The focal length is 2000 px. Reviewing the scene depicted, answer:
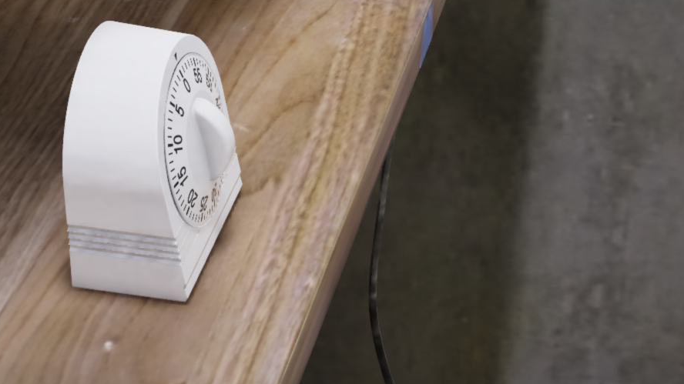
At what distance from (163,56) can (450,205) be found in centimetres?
103.2

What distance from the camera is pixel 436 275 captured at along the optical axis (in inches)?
70.12

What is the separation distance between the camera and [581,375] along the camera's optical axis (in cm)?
180.3

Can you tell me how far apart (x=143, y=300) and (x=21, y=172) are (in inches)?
3.94

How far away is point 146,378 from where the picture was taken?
2.312 ft

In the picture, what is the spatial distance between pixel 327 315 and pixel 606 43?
38.9cm

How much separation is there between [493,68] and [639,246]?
0.21m

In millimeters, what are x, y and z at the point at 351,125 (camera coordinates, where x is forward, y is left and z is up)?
(843, -4, 28)

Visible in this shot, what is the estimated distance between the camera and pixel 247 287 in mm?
749

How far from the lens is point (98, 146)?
71.2 cm

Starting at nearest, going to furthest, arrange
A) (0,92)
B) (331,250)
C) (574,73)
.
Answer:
1. (331,250)
2. (0,92)
3. (574,73)

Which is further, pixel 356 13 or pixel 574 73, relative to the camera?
pixel 574 73

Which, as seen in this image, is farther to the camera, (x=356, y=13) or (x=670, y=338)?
(x=670, y=338)

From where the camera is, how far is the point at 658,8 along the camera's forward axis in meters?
1.59

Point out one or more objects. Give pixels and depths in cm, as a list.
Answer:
- white timer (138, 188): 71.5 cm

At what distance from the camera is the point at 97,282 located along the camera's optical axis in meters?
0.74

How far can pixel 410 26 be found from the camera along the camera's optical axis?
0.91 meters

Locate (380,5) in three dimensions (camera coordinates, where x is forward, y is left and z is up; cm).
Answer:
(92.8, -1.8, 8.7)
